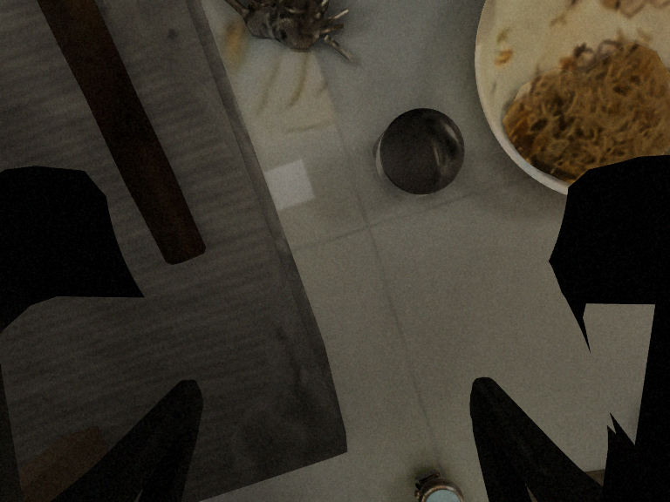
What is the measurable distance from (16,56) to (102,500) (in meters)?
0.388

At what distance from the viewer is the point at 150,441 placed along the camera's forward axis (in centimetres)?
8.2

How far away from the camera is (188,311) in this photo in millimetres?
302

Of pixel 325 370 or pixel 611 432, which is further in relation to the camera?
pixel 325 370

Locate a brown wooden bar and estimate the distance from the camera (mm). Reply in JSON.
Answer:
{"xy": [100, 77], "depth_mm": 252}

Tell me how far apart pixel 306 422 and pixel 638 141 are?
379 mm

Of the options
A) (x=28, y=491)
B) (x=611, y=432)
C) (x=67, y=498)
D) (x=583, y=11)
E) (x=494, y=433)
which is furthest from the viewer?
(x=583, y=11)

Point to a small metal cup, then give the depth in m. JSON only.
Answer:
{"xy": [430, 143], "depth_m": 0.286}

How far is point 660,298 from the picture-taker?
1.5 cm

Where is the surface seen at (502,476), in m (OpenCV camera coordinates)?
(0.049, 0.066, 0.094)

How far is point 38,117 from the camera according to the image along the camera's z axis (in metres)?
0.287

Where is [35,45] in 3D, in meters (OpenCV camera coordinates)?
(-0.263, -0.180, 0.282)

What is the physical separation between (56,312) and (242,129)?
0.804 feet

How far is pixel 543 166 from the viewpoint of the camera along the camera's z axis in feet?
0.888

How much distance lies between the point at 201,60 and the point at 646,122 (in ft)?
1.240

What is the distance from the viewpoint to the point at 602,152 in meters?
0.262

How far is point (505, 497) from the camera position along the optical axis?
0.092 metres

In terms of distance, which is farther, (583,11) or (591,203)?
(583,11)

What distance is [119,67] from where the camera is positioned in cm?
26.7
